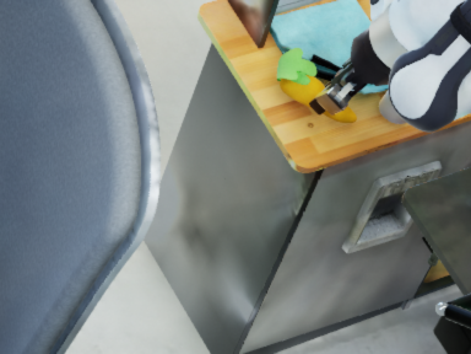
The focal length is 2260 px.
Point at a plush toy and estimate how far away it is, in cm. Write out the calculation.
Location: (297, 82)
Edges: (285, 93), (314, 65)
Size in pixels = √((314 - 285)² + (93 - 65)²) = 40 px
Real size ≈ 5.4 cm
Depth = focal length · real size / size in pixels = 2260 · 5.4 / 40 = 305.1 cm
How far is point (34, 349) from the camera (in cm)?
243.2
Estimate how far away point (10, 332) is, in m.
2.53
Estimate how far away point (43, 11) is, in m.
2.49
